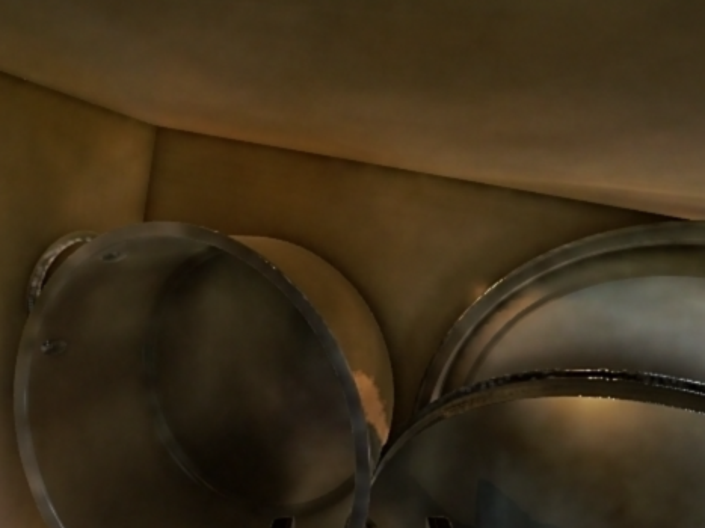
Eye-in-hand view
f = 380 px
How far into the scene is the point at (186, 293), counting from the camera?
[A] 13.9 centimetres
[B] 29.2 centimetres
[B]
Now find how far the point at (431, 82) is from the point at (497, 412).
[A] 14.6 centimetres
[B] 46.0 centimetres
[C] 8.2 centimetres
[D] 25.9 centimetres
[A]
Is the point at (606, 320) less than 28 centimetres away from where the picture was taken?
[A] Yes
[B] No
[A]
